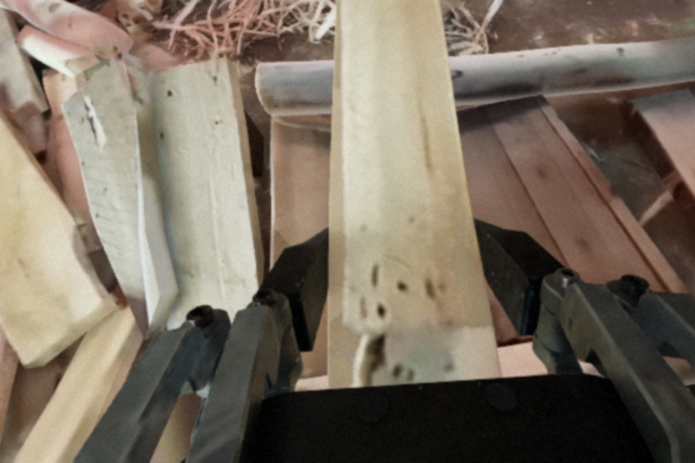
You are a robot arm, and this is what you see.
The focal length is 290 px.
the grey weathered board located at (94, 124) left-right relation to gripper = left
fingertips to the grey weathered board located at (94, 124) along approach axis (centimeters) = 13.3
